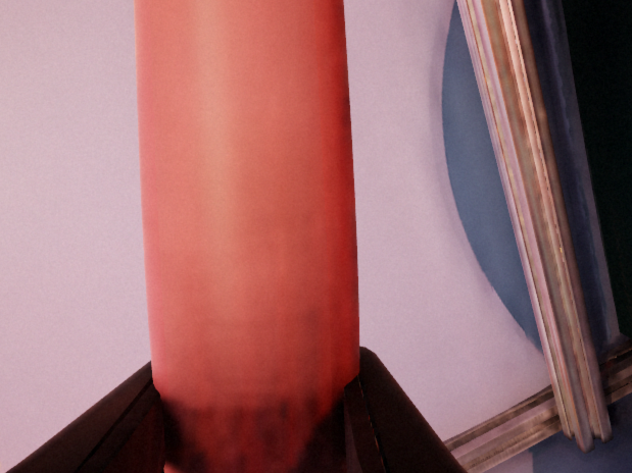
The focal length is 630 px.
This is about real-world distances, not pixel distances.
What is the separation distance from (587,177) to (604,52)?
0.456 ft

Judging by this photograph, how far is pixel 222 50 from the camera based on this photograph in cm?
5.3

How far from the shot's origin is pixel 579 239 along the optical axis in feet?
1.814

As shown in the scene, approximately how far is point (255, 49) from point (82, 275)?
41.5 centimetres

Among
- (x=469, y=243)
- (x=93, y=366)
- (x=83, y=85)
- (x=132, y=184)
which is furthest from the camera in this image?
(x=469, y=243)

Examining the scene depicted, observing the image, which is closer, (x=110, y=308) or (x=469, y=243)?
(x=110, y=308)

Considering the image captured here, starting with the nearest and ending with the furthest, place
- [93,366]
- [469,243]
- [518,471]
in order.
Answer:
[93,366] < [469,243] < [518,471]

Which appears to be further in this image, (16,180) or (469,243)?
(469,243)

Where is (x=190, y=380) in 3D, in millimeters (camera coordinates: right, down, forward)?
(-13, 15, 65)

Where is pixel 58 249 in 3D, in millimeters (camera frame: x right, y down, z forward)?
(-174, 9, 425)

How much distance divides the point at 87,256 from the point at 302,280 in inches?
15.80

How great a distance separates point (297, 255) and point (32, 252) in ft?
1.333

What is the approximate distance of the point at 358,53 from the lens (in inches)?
16.82

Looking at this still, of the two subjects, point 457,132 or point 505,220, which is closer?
point 457,132

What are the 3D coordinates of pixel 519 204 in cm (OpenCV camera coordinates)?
(15.1, -2.4, 46.7)

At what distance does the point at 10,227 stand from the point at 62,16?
0.139 m

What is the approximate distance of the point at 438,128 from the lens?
1.520 ft

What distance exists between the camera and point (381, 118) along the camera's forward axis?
44.8cm

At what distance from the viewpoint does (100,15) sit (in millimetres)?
382

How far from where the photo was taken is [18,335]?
0.437 meters

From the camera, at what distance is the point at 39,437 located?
46.5cm

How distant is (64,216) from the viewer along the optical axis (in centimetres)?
41.8
